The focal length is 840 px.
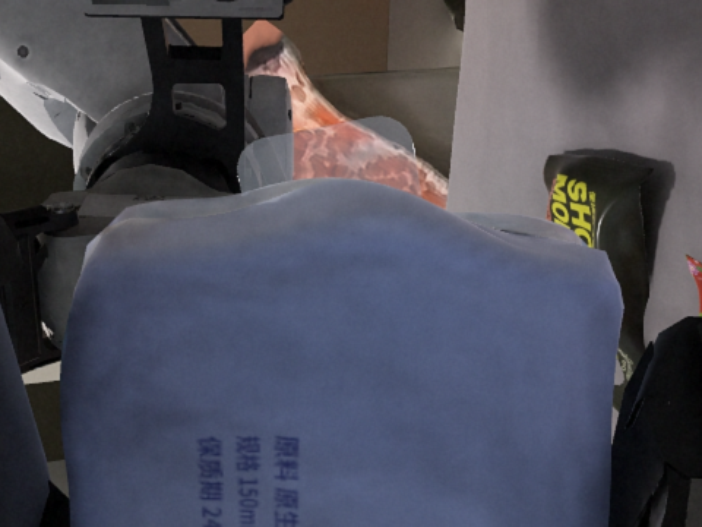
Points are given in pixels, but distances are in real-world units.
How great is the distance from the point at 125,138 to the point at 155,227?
0.702ft

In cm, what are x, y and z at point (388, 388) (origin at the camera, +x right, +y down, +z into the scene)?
(0.5, 1.6, 10.4)

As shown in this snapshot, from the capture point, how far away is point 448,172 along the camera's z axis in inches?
49.36

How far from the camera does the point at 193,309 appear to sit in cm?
10.4

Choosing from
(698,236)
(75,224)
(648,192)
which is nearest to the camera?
(75,224)

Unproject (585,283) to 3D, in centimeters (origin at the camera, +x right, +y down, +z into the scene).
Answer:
(2.8, 0.2, 10.3)

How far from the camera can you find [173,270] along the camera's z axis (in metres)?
0.10

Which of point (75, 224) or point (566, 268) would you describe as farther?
point (75, 224)

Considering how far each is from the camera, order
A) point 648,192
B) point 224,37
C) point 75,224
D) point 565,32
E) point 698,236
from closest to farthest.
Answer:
point 75,224, point 224,37, point 698,236, point 648,192, point 565,32

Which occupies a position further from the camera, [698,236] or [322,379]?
[698,236]

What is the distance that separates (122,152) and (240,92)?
50 mm

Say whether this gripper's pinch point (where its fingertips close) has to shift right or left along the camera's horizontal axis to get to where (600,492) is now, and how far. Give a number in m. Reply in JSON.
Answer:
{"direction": "right", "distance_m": 0.034}

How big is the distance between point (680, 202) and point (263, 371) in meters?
0.31

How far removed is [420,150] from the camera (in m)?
1.24

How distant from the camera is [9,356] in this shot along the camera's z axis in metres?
0.12

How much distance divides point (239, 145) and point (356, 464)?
220 mm

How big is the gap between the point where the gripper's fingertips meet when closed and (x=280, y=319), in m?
0.03

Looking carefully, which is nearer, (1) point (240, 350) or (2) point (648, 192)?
(1) point (240, 350)

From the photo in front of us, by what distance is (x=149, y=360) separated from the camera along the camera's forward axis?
0.349 feet

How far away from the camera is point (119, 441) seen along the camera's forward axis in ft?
0.36

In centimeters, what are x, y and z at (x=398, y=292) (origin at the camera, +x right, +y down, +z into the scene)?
(0.6, 0.3, 10.1)

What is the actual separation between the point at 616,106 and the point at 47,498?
34.8cm

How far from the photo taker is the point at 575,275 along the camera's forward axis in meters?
0.10

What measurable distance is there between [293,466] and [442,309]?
29 mm

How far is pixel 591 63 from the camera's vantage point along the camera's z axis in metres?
0.42

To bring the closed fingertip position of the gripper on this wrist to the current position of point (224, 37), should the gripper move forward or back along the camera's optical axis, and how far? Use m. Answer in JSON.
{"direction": "forward", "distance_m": 0.149}

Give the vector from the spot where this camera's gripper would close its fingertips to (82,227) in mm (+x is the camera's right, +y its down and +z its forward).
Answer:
(-78, -18, 117)
